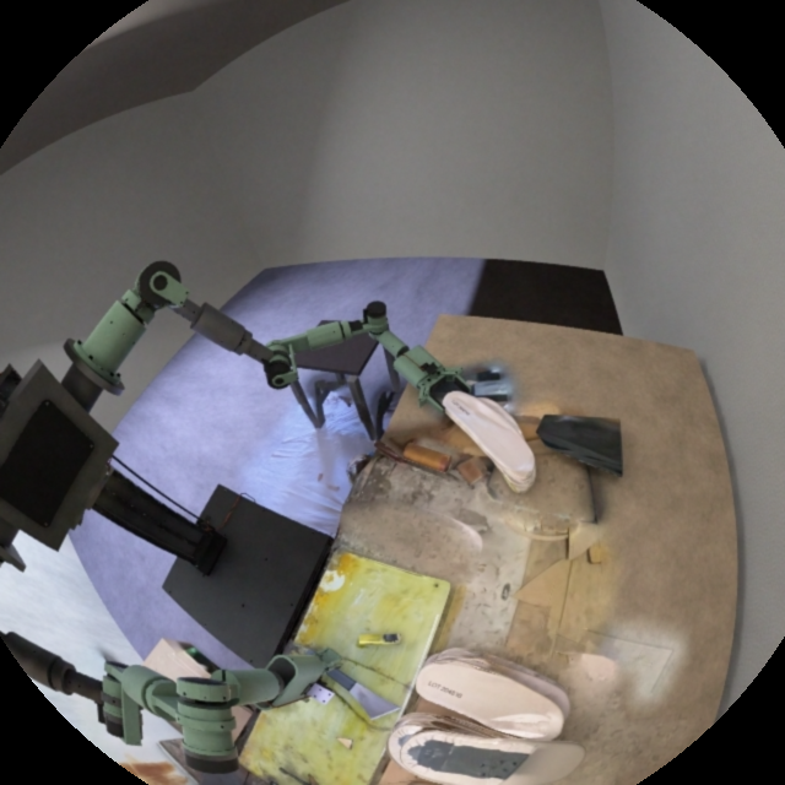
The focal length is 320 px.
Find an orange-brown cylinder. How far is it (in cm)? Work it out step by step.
Position in the image: (440, 463)
Endpoints: (404, 449), (451, 465)
Size in pixels = sqrt((451 - 404)^2 + (465 - 449)^2) = 50 px
True size ≈ 11.2 cm
Depth = focal length * true size / size in pixels = 320 * 11.2 / 50 = 71.7 cm
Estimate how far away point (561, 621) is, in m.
0.427
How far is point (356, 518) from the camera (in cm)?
67.3
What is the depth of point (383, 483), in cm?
71.9
